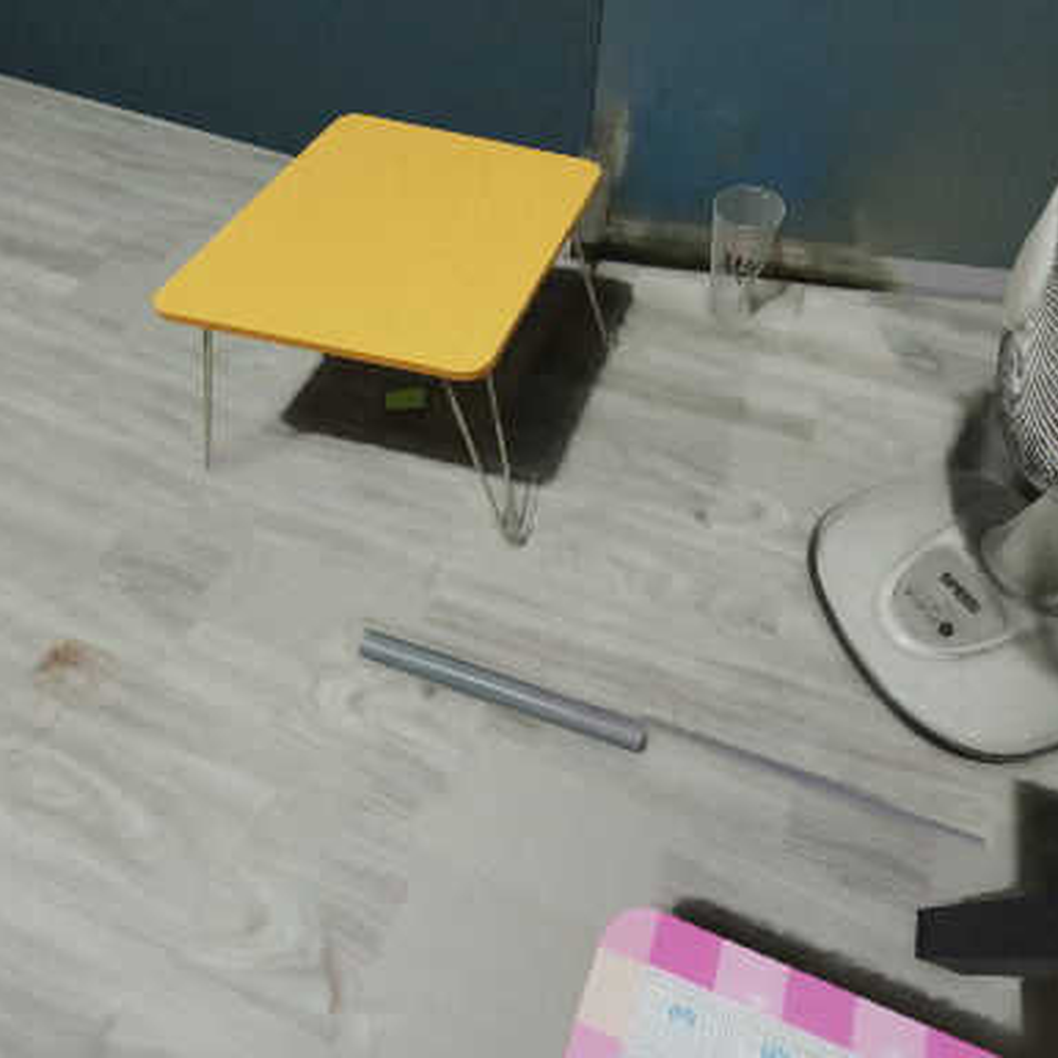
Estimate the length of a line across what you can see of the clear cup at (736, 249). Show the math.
Real size ≈ 8.3 cm
Edge pixels: (711, 248), (768, 252)
Size in pixels = √((768 - 711)² + (252 - 248)²) = 57 px
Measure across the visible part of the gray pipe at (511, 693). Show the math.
Real size ≈ 32.1 cm
Edge pixels: (358, 641), (641, 738)
Size in pixels = √((641 - 358)² + (738 - 641)²) = 299 px
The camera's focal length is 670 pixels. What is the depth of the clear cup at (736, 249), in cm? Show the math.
Distance = focal length × real size / size in pixels = 670 × 8.3 / 57 = 97.6 cm
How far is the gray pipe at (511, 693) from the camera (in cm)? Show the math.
Distance = focal length × real size / size in pixels = 670 × 32.1 / 299 = 71.9 cm
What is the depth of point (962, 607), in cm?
75.4
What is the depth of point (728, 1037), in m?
0.352
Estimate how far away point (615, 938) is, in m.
0.374
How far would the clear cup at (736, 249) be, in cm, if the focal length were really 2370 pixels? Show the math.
Distance = focal length × real size / size in pixels = 2370 × 8.3 / 57 = 345.1 cm
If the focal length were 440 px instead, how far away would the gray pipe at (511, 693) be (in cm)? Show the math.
Distance = focal length × real size / size in pixels = 440 × 32.1 / 299 = 47.2 cm
